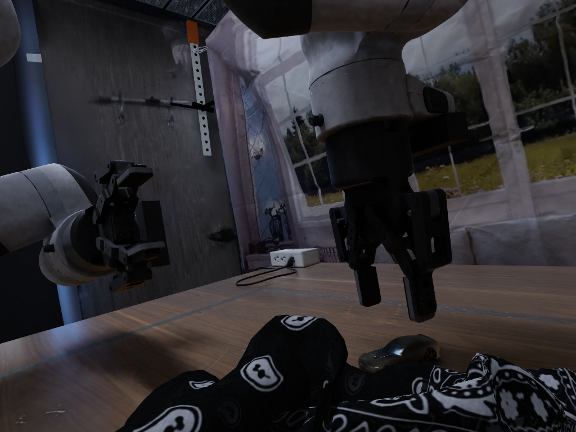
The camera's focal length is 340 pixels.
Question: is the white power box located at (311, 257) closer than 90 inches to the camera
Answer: Yes.

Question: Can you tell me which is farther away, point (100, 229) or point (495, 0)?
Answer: Point (495, 0).

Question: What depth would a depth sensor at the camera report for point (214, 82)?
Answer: 47.7 inches.

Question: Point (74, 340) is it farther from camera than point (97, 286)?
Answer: No.

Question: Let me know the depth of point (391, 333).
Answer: 15.7 inches.

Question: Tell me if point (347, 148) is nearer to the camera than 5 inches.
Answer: No.

